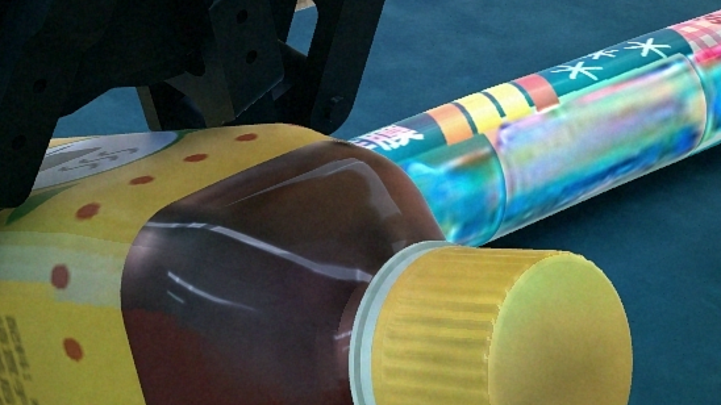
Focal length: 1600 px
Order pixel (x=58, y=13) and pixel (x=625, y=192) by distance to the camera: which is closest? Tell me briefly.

Pixel (x=58, y=13) is the nearer one.

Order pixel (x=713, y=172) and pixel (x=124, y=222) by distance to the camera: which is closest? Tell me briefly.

Pixel (x=124, y=222) is the nearer one.

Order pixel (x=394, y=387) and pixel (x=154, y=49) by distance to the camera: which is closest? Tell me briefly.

Pixel (x=394, y=387) is the nearer one.

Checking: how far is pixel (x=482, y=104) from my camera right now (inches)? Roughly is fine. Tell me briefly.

It's roughly 19 inches from the lens.

